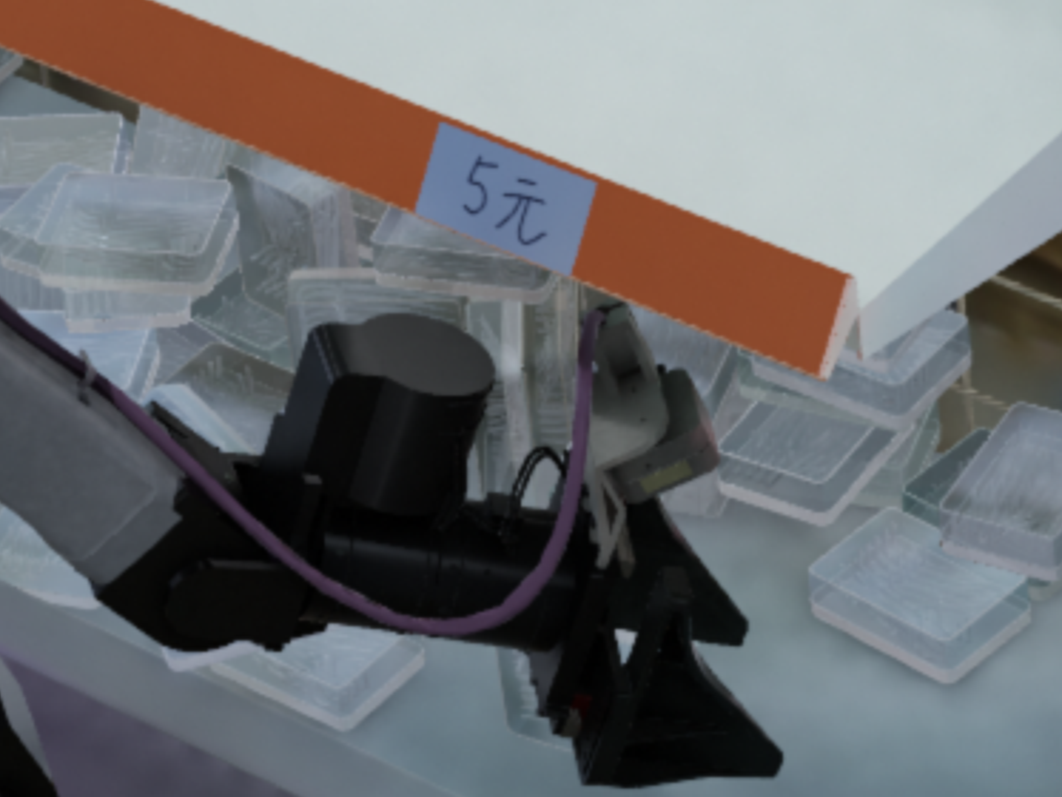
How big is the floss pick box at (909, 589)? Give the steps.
Physical size ≈ 8.5 cm
Edges: (832, 549), (1004, 640)
Apparent size = √((1004 − 832)² + (640 − 549)²) = 195 px
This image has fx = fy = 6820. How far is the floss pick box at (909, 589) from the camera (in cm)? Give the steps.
Depth = focal length × physical size / apparent size = 6820 × 8.5 / 195 = 297.3 cm
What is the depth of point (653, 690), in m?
2.709
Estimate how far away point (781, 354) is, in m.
2.516
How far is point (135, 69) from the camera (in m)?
2.704
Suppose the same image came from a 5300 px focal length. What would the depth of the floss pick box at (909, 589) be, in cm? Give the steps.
Depth = focal length × physical size / apparent size = 5300 × 8.5 / 195 = 231.0 cm
